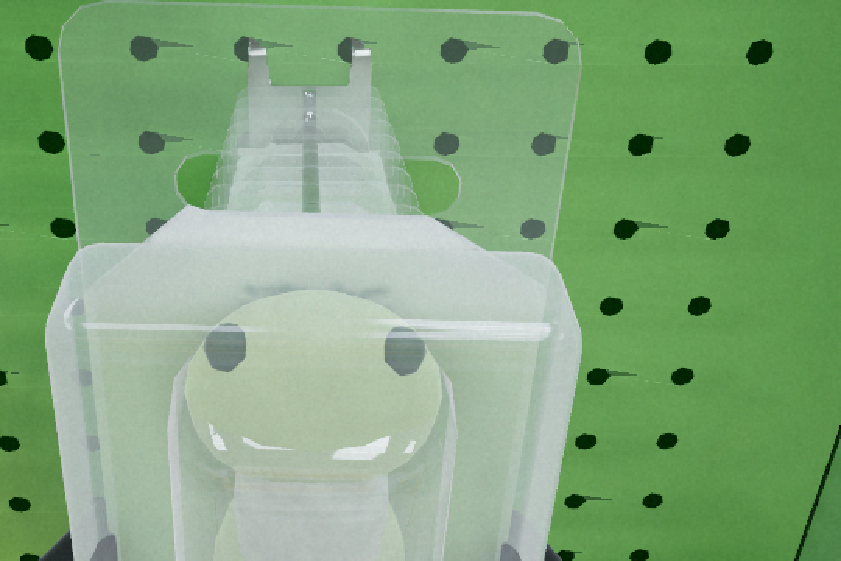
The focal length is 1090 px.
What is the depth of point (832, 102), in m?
0.275
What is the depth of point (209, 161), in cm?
27.9
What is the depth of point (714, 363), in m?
0.319
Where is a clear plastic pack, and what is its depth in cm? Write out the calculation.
Location: (263, 404)
Edges: (62, 280), (563, 280)
Apparent span = 563 - 62 = 501 px
Actual span ≈ 3.4 cm
Depth = focal length × actual span / apparent span = 1090 × 3.4 / 501 = 7.4 cm
